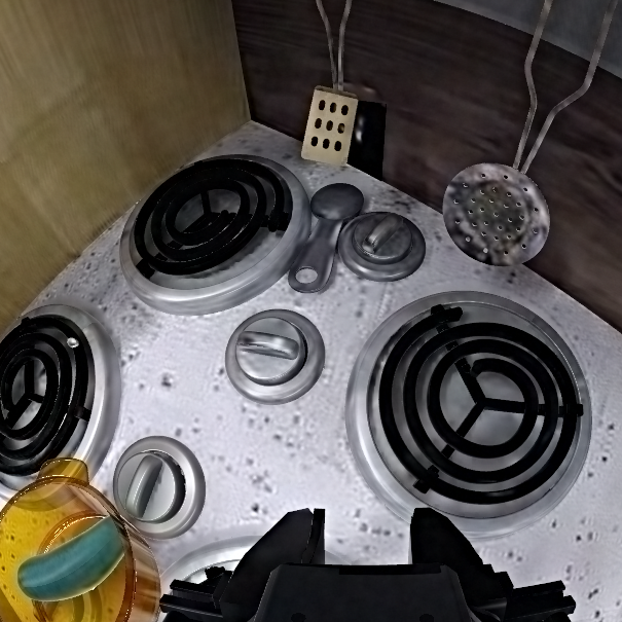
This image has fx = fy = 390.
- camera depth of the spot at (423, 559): 80 millimetres
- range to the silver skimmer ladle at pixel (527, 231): 143 millimetres
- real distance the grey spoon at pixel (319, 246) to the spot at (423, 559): 189 millimetres
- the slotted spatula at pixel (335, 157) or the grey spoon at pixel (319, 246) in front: The slotted spatula
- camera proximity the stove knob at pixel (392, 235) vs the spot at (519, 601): The spot at (519, 601)
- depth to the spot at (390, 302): 220 millimetres
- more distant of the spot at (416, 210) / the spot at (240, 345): The spot at (416, 210)
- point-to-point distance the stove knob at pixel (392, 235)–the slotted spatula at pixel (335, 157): 64 millimetres
